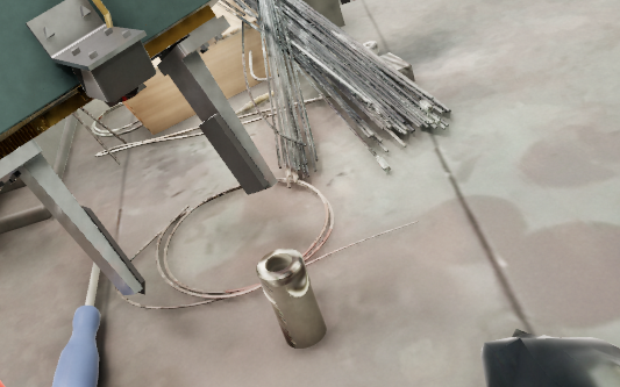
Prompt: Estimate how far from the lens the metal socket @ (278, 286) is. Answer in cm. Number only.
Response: 36.3

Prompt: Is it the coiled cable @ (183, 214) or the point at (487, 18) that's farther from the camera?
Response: point at (487, 18)

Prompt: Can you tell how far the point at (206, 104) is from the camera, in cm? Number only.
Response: 38.2

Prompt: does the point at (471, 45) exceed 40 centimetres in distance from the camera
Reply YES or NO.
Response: YES

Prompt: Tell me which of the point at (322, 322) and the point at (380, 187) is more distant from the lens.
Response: point at (380, 187)

